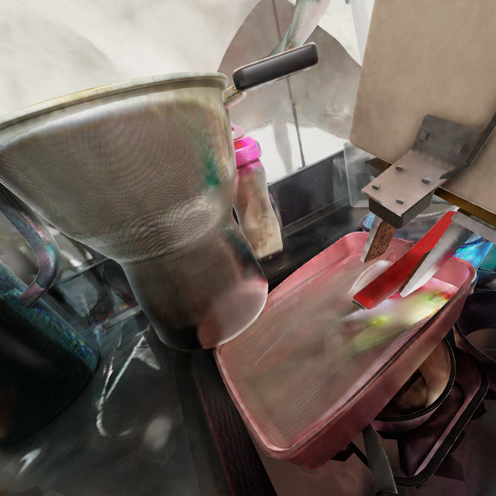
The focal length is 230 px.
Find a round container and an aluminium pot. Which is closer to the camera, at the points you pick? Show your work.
Round container: pixel (441, 380), depth: about 20.4 cm
Aluminium pot: pixel (154, 148), depth: about 12.1 cm
Compare the depths: 12.1 < 20.4
Closer to the camera: aluminium pot
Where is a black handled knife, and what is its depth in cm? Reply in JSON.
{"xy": [372, 443], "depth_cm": 17.7}
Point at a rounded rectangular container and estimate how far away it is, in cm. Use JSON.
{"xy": [472, 386], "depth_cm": 20.8}
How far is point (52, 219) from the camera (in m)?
0.139
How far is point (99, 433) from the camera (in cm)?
18.4
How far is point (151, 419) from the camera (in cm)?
18.1
